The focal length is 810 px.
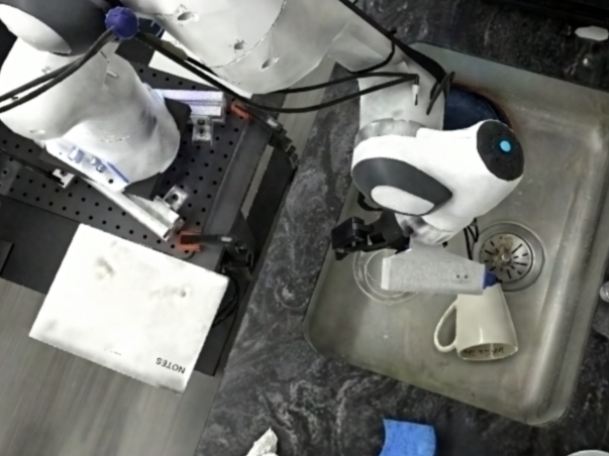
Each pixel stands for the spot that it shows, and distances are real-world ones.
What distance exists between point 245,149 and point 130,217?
0.23m

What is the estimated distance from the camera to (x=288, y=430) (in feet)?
3.77

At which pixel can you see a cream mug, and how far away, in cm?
(478, 322), 122.7 cm

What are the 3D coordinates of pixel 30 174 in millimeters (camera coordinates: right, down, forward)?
(-475, -94, 1394)

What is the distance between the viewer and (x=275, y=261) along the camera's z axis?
1.21 m

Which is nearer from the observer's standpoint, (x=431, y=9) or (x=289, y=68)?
(x=289, y=68)

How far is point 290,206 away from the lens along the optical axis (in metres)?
1.24

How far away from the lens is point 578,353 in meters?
1.18

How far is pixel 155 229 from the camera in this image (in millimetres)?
1309

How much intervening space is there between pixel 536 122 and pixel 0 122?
0.94 m

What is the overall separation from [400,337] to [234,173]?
0.40 m

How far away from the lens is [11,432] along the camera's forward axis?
80.35 inches

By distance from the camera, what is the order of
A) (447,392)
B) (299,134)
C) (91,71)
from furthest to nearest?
(299,134) → (447,392) → (91,71)

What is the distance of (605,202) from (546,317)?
0.21 meters

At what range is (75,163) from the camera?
1.32 m

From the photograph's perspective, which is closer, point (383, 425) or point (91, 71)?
point (91, 71)

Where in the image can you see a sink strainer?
(496, 255)

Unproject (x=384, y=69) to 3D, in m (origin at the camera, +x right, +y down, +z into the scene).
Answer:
(0.088, -0.175, 0.886)

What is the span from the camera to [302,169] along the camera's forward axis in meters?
1.25
